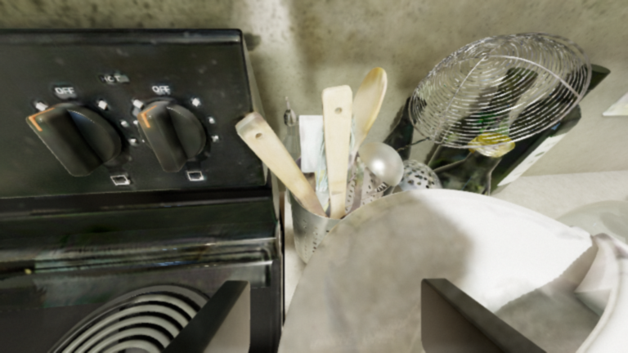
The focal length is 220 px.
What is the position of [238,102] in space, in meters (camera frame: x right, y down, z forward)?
(-0.065, -0.064, 0.189)

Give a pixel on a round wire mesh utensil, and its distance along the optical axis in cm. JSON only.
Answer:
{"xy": [499, 37], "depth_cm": 21.0}

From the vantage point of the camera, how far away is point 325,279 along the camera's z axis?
0.136 metres

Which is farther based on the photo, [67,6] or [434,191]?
[67,6]

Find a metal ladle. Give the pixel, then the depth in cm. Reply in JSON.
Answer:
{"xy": [375, 162], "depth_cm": 21.7}

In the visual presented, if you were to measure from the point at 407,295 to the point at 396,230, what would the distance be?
0.137ft

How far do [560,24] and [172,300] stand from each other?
608mm

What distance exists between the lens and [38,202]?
28.5cm

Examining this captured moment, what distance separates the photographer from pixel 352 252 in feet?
0.482

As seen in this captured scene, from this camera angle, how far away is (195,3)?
22.7 cm

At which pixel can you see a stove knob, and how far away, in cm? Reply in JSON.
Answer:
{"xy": [175, 131], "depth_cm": 18.2}

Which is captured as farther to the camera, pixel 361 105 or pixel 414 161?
pixel 414 161

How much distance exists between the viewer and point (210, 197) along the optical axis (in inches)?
11.88

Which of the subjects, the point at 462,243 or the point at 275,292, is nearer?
the point at 462,243

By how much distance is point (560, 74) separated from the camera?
0.329 m

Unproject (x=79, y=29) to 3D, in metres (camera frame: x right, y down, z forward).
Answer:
(-0.167, -0.105, 0.157)

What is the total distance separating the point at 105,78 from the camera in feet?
0.558

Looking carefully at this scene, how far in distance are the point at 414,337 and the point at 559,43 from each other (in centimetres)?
28.2

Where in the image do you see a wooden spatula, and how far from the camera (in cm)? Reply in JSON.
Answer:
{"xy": [331, 118], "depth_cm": 20.3}

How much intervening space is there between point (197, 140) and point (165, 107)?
0.110 ft

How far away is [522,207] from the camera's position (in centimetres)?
17.4
